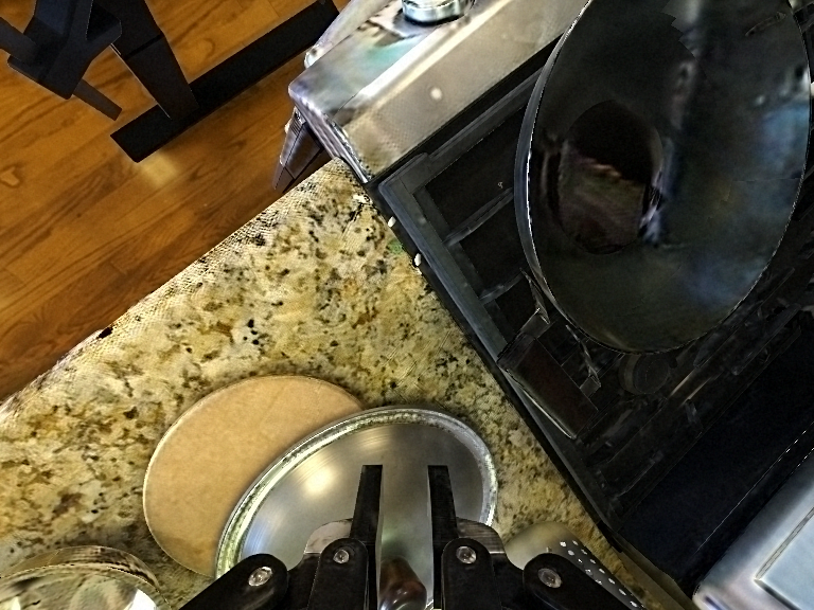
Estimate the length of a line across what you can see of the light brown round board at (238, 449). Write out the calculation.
Physical span ≈ 16.2 cm
Edge pixels: (155, 541), (308, 374)
Apparent span = √((308 - 155)² + (541 - 374)²) = 226 px
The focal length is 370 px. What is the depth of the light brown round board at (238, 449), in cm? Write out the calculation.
Distance from the camera = focal length · physical span / apparent span = 370 · 16.2 / 226 = 26.5 cm
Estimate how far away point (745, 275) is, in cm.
31.4
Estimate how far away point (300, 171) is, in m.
0.472
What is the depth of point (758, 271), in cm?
31.0
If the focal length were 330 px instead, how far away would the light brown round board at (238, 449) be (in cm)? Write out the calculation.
Distance from the camera = focal length · physical span / apparent span = 330 · 16.2 / 226 = 23.7 cm
